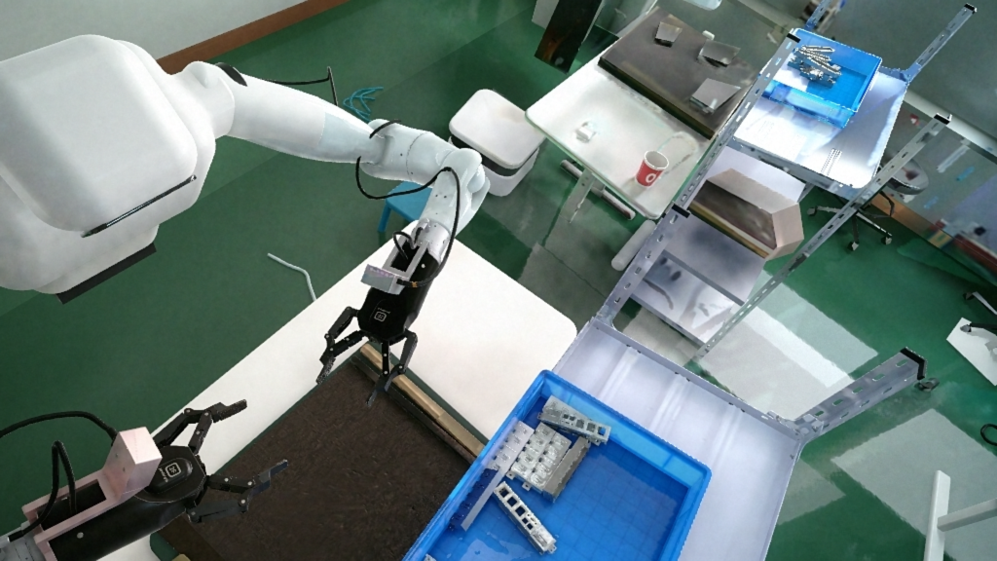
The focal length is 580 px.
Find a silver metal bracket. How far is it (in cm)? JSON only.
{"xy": [465, 514], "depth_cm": 94.9}
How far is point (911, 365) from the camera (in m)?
0.943
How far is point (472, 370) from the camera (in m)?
1.499
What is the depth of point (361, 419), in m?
1.325
